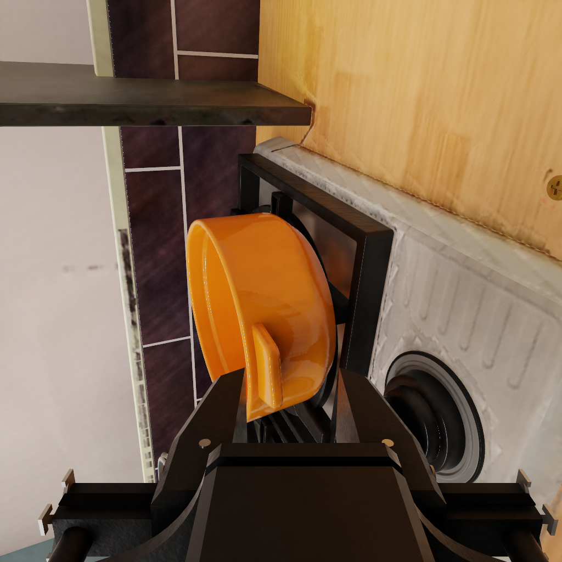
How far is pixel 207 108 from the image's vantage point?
0.226 metres

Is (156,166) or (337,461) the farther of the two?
(156,166)

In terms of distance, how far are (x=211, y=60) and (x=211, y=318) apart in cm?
16.7

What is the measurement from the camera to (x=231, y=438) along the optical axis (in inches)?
3.99

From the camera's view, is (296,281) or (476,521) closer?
(476,521)

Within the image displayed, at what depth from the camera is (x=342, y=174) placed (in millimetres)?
215

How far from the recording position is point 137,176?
30.1 centimetres

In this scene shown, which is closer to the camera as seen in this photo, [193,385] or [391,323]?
[391,323]

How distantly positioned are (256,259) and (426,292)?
0.063 meters

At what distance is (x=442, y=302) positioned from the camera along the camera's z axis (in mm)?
155

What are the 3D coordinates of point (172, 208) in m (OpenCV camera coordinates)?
(-0.077, -0.051, 0.321)

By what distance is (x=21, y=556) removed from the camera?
1.506ft

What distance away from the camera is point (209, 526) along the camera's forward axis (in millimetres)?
54

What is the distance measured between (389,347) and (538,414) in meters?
0.066

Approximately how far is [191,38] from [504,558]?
0.304 metres

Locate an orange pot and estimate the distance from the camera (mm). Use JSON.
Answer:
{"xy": [238, 307], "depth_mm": 160}

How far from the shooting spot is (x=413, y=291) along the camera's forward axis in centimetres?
16.8

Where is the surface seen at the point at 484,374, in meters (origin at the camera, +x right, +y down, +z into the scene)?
(0.064, 0.029, 0.143)
